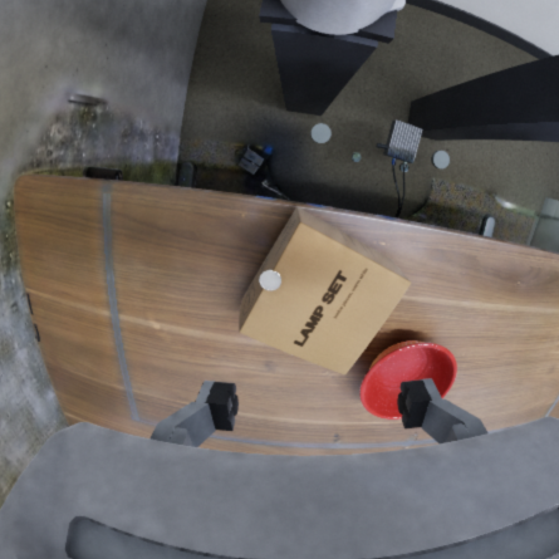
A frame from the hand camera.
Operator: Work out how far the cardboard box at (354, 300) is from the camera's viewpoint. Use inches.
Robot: 13.7 inches
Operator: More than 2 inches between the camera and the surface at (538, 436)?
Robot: yes
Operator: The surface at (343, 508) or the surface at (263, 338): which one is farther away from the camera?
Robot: the surface at (263, 338)
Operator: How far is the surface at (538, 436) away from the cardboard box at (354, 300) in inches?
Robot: 10.9 inches
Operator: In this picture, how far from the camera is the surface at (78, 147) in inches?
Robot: 22.0 inches
